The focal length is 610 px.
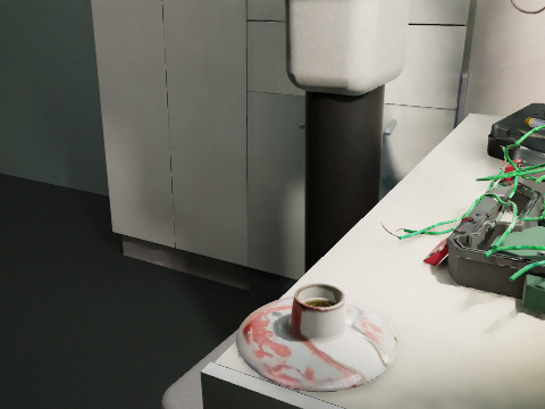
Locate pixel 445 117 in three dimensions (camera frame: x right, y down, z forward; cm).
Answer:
(42.6, -21.4, 150.7)

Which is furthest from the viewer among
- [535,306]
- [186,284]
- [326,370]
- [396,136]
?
[186,284]

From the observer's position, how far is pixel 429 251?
2.227ft

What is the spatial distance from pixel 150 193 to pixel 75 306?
1.484 ft

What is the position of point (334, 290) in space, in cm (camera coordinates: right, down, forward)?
(5.3, 7.3, 51.7)

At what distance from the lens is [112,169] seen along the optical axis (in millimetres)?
2155

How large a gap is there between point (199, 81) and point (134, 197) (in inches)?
20.97

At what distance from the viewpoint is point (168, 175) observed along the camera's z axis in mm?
2029

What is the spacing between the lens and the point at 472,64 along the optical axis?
1439 mm

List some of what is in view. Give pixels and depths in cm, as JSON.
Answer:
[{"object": "white lamp holder", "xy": [317, 327], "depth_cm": 49.2}]

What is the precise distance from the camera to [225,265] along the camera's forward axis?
209.2cm

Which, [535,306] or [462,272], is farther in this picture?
[462,272]

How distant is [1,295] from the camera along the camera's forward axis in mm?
2068

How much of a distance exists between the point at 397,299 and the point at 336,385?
0.151m

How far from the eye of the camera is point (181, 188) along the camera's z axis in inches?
79.46

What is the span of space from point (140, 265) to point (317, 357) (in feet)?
6.115

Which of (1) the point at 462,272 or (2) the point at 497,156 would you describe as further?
(2) the point at 497,156

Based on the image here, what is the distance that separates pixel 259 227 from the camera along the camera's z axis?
1906 mm
